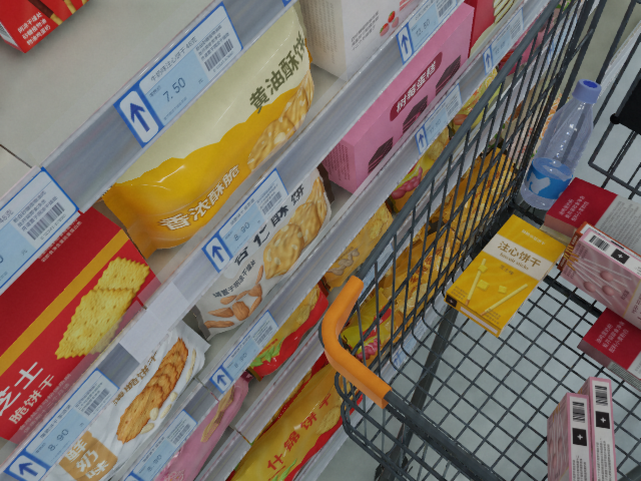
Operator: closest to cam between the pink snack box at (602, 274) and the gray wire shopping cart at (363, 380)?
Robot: the gray wire shopping cart
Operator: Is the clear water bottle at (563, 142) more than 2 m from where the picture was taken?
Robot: nope
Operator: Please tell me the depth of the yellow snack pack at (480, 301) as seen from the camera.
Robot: roughly 0.906 m
